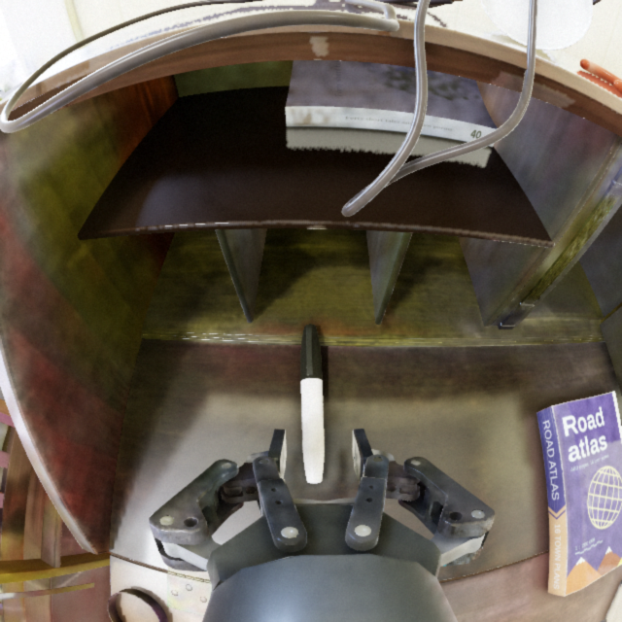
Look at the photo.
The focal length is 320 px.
fingertip-to-surface at column 138, row 136 lateral offset:
Left 18 centimetres.
fingertip-to-surface at column 190, row 439 lateral offset:
Left 11 centimetres.
fingertip offset to the surface at column 299, row 277:
Left 2 centimetres, up 11 centimetres, forward 14 centimetres.
jaw tips to the white marker at column 310, row 414 forward along the gripper's pointing direction:
5 centimetres.
depth to the surface at column 190, row 439:
25 centimetres.
the surface at column 138, row 136 ahead of fingertips along the approach axis:
9 centimetres.
